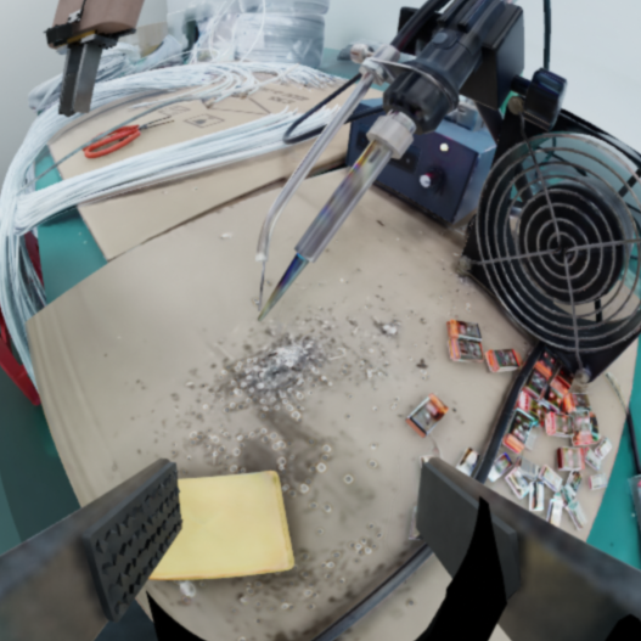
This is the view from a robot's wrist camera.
Measured from the camera, pixel (427, 331) is 17 centimetres away.
Looking at the black cooling fan at (558, 246) and the blue soldering station at (420, 144), what sits nearer the lens is the black cooling fan.
The camera is separated from the black power cord at (319, 640) by 7 centimetres.
Pixel (269, 467) lies at roughly 12 centimetres from the camera.
How much farther pixel (627, 382) is than pixel (325, 612) from the camera: 7 centimetres.
